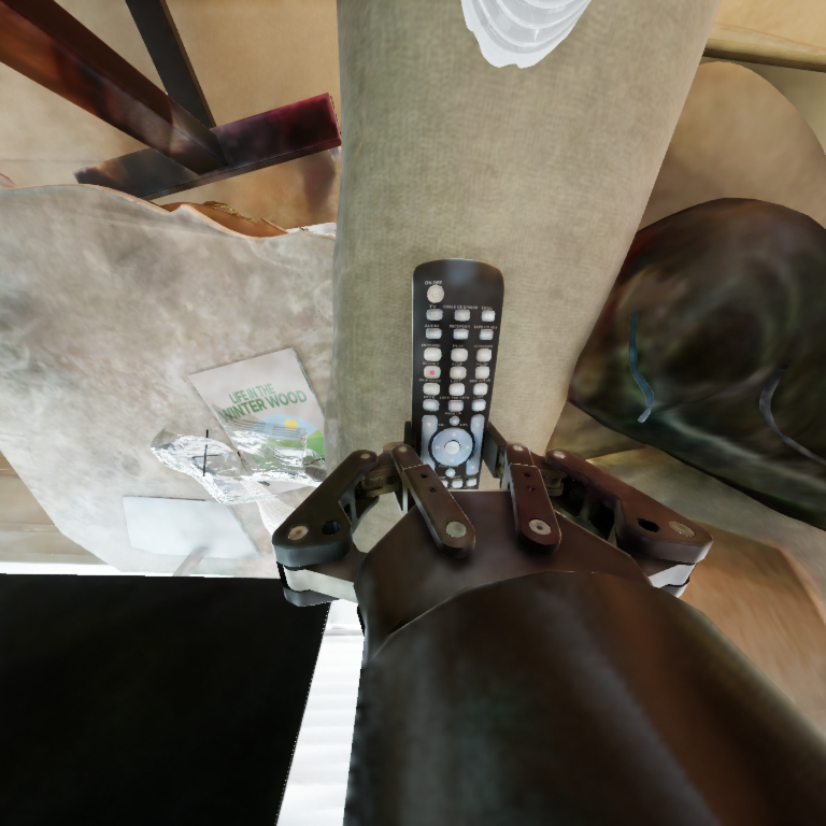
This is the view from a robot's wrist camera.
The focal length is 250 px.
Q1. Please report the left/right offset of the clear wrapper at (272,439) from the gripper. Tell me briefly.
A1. Just about 20.6cm left.

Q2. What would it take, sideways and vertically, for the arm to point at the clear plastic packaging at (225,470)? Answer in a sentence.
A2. It needs 29.2cm left and 13.1cm down.

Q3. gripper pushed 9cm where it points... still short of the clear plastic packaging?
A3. yes

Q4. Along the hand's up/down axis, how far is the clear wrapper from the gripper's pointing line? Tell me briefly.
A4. Approximately 7.5cm down.

